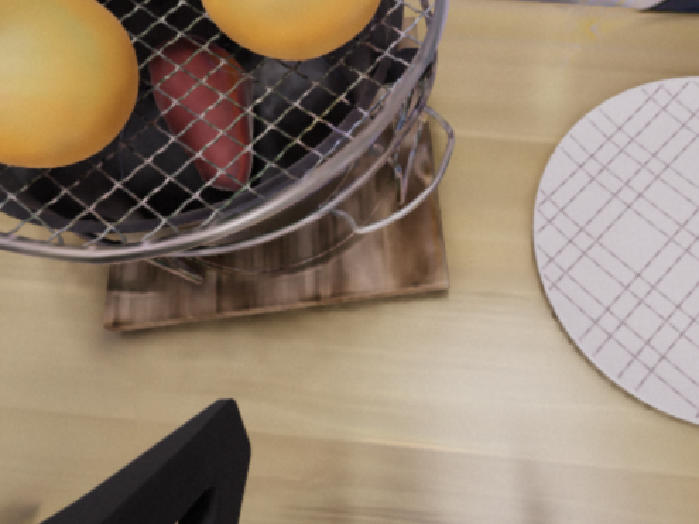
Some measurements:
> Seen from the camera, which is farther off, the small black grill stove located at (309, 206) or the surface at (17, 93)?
The farther one is the small black grill stove located at (309, 206).
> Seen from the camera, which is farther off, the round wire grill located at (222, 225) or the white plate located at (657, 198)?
The farther one is the white plate.
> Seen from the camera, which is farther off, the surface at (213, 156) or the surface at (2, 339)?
The farther one is the surface at (2, 339).
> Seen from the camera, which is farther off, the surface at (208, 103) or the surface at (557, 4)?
The farther one is the surface at (557, 4).
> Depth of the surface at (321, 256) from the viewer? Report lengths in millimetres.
It's roughly 388 millimetres from the lens.
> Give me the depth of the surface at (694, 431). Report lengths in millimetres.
326 millimetres from the camera.
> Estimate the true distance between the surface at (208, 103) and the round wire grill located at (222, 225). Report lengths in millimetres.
Somewhere around 133 millimetres.
